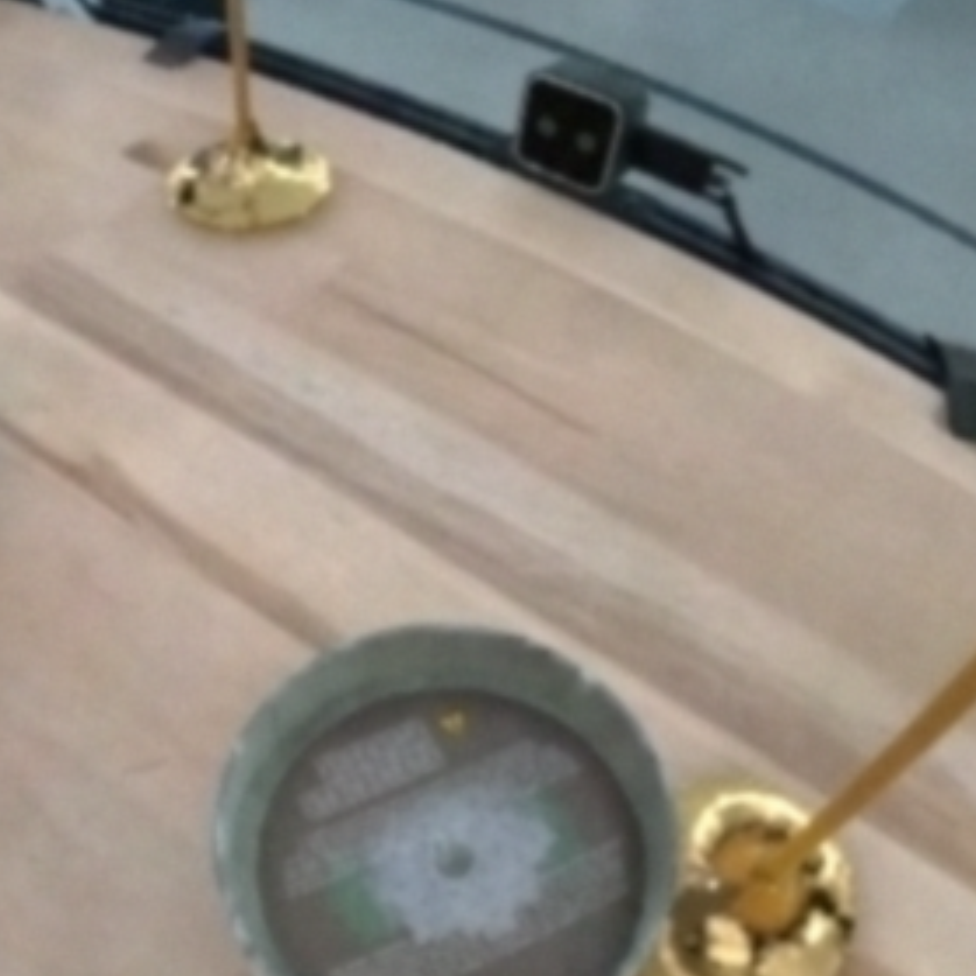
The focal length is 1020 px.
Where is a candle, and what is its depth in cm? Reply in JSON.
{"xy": [253, 778], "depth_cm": 18.0}
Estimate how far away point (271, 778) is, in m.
0.181
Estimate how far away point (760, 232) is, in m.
1.739
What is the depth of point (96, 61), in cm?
47.8
